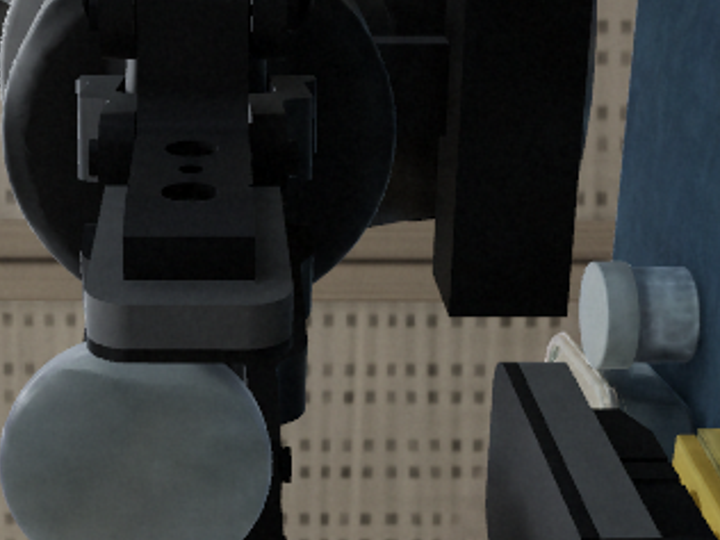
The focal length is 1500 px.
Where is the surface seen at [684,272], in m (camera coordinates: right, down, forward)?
(0.161, 0.001, 0.770)

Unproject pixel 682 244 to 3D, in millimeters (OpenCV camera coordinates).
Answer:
(164, -13, 788)

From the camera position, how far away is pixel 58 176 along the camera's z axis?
10.92 inches

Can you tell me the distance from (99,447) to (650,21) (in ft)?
2.363

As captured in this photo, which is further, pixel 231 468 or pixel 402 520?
pixel 402 520

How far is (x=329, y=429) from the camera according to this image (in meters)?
1.158

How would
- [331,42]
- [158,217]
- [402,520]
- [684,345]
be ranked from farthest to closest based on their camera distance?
[402,520] > [684,345] > [331,42] > [158,217]

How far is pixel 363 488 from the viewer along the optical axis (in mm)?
1175

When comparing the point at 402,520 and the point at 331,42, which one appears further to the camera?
the point at 402,520

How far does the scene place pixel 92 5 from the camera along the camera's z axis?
0.623 feet

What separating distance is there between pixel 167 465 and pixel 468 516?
1.048 metres

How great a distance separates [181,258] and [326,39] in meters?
0.122

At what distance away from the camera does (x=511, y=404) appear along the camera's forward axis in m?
0.152

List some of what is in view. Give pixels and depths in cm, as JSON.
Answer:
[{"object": "white disc", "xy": [90, 506], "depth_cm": 16.1}]

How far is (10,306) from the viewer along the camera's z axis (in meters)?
1.107

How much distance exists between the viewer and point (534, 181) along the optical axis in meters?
0.312

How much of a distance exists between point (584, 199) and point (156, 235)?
1.002m

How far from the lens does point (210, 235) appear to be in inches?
6.22
